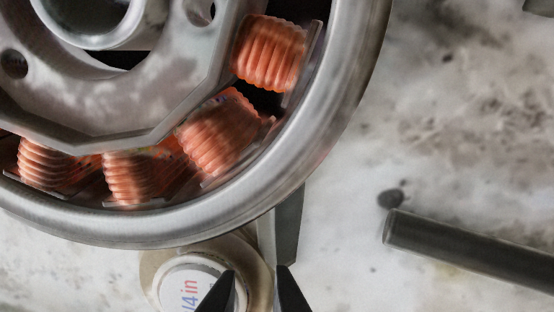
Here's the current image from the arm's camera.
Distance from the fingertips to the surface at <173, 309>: 39 millimeters.
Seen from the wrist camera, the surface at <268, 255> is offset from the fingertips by 4 millimeters right.
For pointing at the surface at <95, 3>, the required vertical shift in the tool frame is up.
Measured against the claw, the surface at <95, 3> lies left.
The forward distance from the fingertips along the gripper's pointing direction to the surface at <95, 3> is 16 millimeters.
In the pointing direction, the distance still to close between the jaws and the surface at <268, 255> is 16 millimeters.
